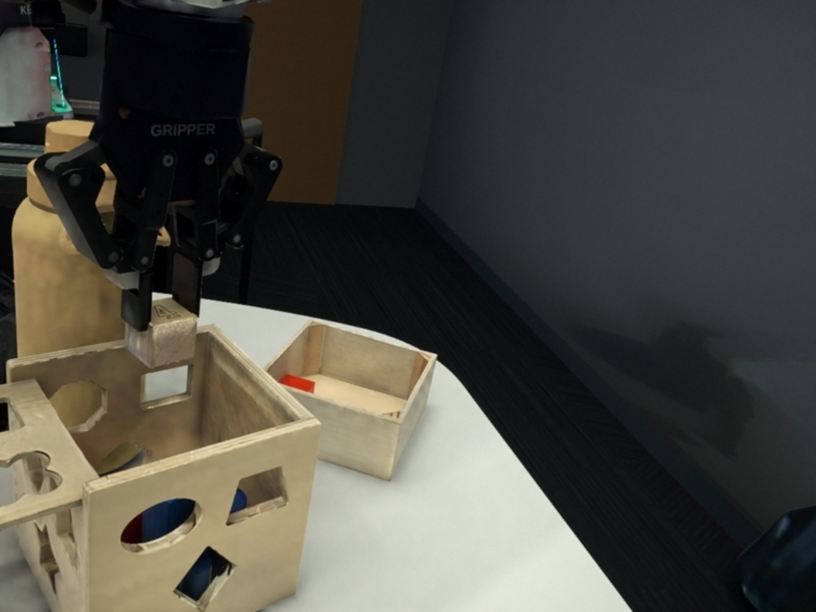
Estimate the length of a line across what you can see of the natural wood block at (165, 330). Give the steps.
Real size ≈ 4.4 cm
Edges: (124, 341), (196, 323)
Size in the image = √((196 - 124)² + (341 - 323)²) = 74 px
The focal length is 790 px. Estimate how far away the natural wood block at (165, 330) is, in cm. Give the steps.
Distance = focal length · real size / size in the image = 790 · 4.4 / 74 = 47.0 cm
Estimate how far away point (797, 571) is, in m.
1.547
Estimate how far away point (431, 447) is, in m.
0.719
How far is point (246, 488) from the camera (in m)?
0.548
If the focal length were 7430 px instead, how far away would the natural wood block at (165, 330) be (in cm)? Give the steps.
Distance = focal length · real size / size in the image = 7430 · 4.4 / 74 = 441.8 cm
